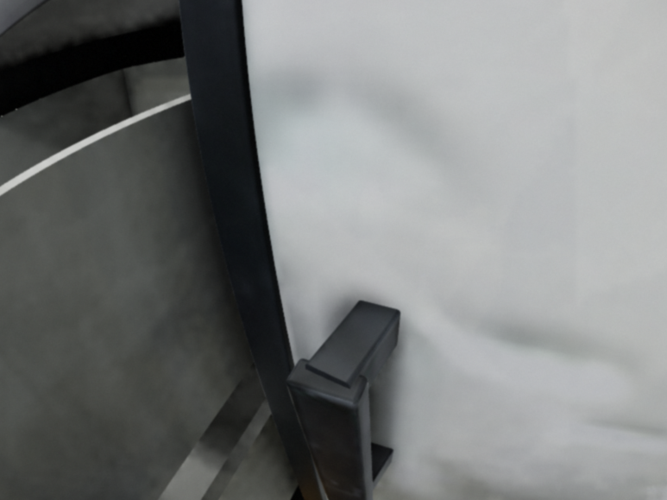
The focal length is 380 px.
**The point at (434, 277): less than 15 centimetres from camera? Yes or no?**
yes

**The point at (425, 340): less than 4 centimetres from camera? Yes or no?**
no

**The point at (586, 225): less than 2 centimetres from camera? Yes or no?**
no

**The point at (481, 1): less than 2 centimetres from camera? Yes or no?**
no

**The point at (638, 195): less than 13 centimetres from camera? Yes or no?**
yes

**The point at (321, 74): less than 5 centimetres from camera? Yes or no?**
no

